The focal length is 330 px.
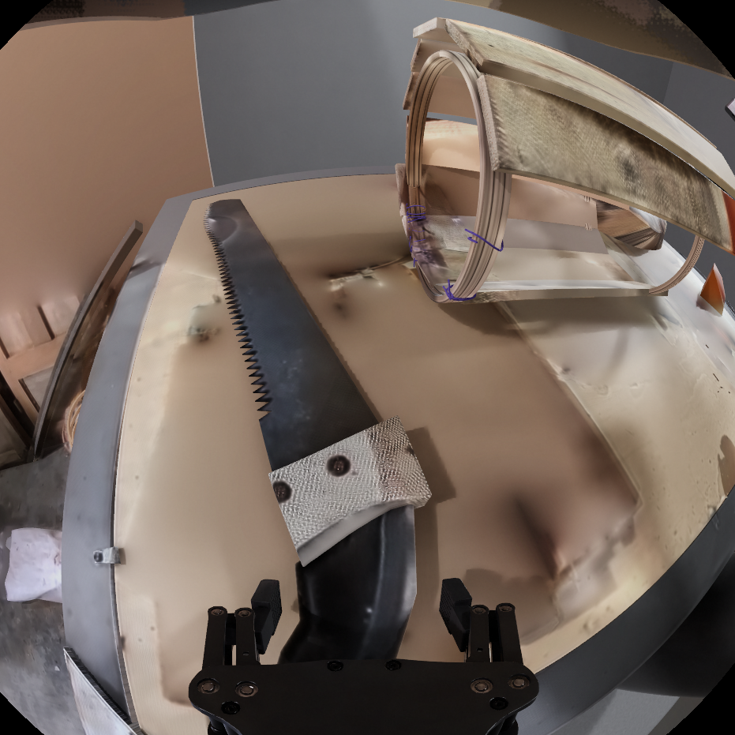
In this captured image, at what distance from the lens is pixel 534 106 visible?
105mm

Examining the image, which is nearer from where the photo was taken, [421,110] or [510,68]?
[510,68]

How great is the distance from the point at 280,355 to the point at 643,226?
0.56 meters

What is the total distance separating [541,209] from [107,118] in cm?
77.5

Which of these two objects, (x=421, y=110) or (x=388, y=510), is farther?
(x=421, y=110)

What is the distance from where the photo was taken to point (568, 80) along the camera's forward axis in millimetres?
104

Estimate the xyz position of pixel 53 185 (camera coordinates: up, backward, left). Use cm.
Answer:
(38.3, -38.0, 64.3)

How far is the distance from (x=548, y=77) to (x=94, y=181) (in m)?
0.75

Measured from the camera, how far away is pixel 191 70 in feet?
1.27

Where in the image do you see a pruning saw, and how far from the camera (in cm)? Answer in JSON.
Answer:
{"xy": [348, 488], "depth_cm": 14.2}

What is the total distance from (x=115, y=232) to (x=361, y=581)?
2.443 feet

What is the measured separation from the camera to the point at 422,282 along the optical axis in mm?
269

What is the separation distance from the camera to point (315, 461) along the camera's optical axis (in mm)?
150

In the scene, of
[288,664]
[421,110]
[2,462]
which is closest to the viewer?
[288,664]

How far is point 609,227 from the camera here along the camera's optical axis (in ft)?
1.29

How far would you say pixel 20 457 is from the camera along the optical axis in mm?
585

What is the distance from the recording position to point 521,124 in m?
0.11

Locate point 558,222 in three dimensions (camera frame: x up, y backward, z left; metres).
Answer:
(0.179, -0.334, -0.237)
